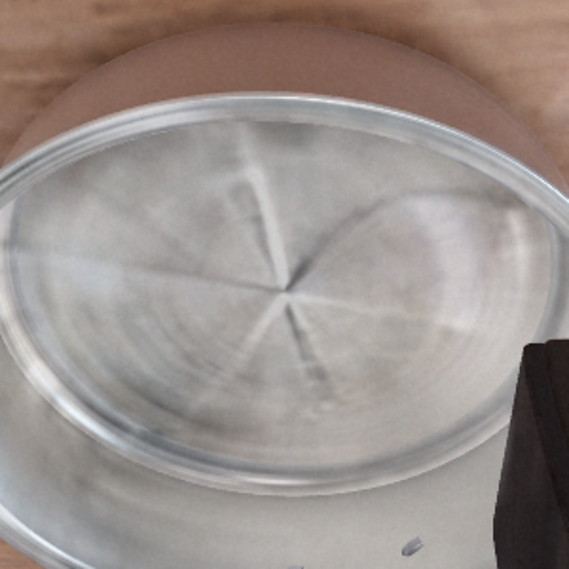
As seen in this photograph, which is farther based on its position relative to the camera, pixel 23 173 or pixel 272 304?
pixel 272 304

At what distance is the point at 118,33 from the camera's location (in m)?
0.146

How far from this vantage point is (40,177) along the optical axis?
125 millimetres

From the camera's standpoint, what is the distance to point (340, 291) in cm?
17.0

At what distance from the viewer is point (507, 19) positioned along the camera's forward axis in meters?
0.142

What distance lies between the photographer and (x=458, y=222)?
161mm

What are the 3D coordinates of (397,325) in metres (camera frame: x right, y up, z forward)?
(0.018, -0.006, 0.174)

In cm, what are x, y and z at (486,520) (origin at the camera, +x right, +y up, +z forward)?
(3.2, -3.8, 17.5)

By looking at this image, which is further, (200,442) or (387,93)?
(200,442)

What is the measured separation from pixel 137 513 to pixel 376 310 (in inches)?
2.10

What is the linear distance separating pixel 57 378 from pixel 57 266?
2.3 centimetres

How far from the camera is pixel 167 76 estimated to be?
0.434ft

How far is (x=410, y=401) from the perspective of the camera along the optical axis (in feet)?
0.607

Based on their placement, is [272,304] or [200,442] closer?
[272,304]

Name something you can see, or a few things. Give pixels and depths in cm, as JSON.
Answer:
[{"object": "silver metal pan", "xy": [293, 384], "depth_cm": 18.3}]

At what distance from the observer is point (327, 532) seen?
189 mm

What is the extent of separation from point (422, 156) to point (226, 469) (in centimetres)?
7.2

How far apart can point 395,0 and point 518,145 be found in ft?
0.078
